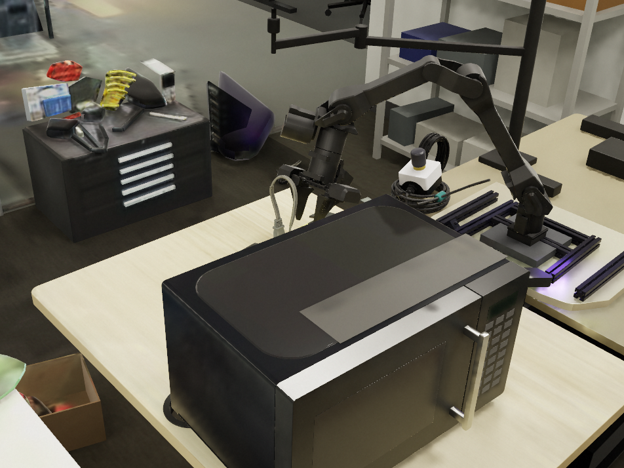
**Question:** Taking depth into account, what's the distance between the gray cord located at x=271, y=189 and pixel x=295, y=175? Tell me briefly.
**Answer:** ~0.09 metres

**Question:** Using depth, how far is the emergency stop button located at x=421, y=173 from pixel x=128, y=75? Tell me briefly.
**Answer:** Approximately 1.88 metres.

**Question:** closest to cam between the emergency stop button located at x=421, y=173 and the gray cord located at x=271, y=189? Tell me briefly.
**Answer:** The gray cord is the nearer one.

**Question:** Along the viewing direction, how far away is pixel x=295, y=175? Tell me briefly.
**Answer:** Looks like 1.56 metres.

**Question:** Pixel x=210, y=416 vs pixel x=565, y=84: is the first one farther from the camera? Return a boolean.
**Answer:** False

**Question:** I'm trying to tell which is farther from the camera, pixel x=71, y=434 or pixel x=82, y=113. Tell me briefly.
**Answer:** pixel x=82, y=113

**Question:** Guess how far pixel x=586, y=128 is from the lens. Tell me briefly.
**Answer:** Looks like 2.20 metres.

